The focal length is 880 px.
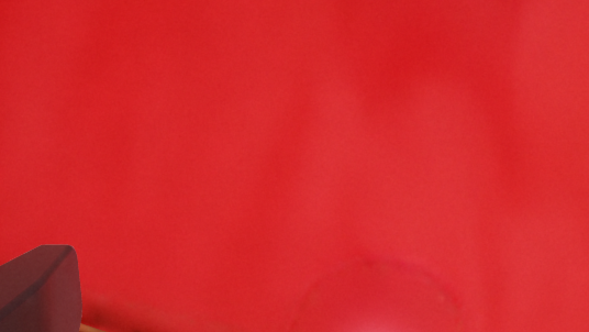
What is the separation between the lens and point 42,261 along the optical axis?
0.333 ft

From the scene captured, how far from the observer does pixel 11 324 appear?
0.088 meters

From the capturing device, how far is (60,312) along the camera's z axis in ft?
0.335

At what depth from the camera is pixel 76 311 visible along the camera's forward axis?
0.359 feet

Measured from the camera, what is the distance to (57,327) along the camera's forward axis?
10.1cm

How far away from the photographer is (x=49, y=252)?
105 mm

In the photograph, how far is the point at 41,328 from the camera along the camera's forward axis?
0.095m

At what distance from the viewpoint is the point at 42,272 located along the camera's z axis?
0.320 ft
